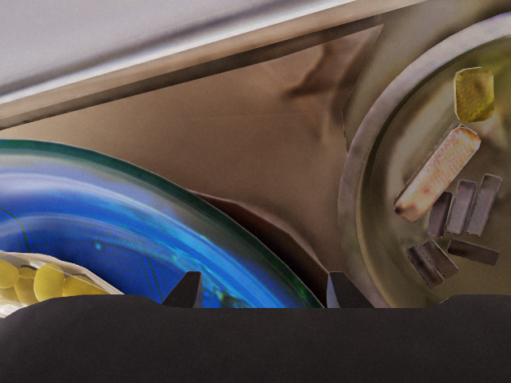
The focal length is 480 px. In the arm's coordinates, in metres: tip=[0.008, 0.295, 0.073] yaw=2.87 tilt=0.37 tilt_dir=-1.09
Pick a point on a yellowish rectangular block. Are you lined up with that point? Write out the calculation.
Yellowish rectangular block: at (469, 97)
Going straight down, the gripper lands at: (328, 162)
Error right in the picture: about 0.072 m
Error up in the picture: about 0.042 m
Picture right, in the arm's axes = (cos(yaw), sin(yaw)) = (cos(2.87), sin(2.87)) = (-0.963, 0.268)
Picture up, in the arm's axes = (-sin(yaw), cos(yaw)) = (-0.268, -0.963)
Move = error right * picture right + error up * picture up = 0.072 * (-0.963, 0.268) + 0.042 * (-0.268, -0.963) = (-0.081, -0.021) m
Target = tip + move = (0.008, 0.295) + (-0.081, -0.021) = (-0.073, 0.274) m
Length of the move = sqrt((-0.081)^2 + (-0.021)^2) = 0.084 m
Lined up (within 0.02 m)? 0.084 >= 0.02, so no
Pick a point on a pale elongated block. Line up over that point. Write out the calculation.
Pale elongated block: at (444, 159)
Going straight down, the gripper lands at: (328, 162)
Error right in the picture: about 0.064 m
Error up in the picture: about 0.009 m
Picture right, in the arm's axes = (cos(yaw), sin(yaw)) = (cos(2.87), sin(2.87)) = (-0.963, 0.268)
Picture up, in the arm's axes = (-sin(yaw), cos(yaw)) = (-0.268, -0.963)
Move = error right * picture right + error up * picture up = 0.064 * (-0.963, 0.268) + 0.009 * (-0.268, -0.963) = (-0.064, 0.008) m
Target = tip + move = (0.008, 0.295) + (-0.064, 0.008) = (-0.056, 0.303) m
Length of the move = sqrt((-0.064)^2 + 0.008^2) = 0.064 m
Lined up to begin with (within 0.02 m)? 0.064 >= 0.02, so no
